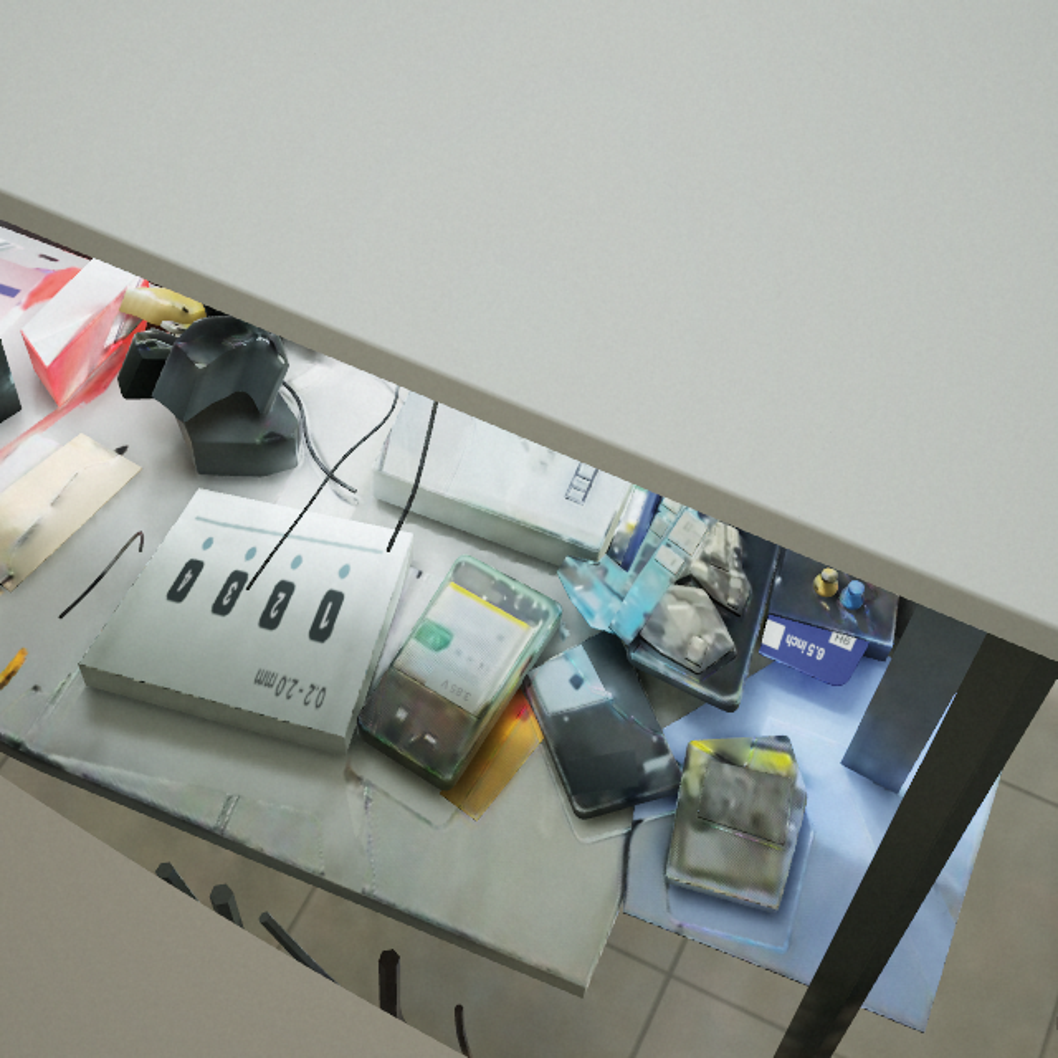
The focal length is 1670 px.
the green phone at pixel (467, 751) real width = 11 cm
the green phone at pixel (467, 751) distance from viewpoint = 110 cm
